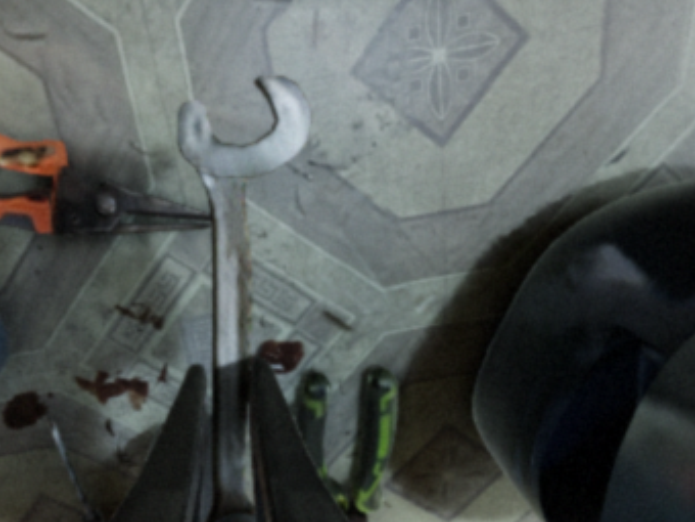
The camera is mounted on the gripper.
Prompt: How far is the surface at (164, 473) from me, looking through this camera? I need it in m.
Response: 0.060 m, roughly.

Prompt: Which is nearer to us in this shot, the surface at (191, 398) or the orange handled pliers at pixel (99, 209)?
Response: The surface at (191, 398) is closest.

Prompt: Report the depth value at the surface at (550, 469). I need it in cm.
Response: 28.8 cm.

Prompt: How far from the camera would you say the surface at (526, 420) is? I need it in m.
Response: Depth: 0.298 m.

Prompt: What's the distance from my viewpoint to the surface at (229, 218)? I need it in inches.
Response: About 3.3 in from the camera.

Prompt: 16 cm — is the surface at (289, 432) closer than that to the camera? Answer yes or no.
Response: Yes

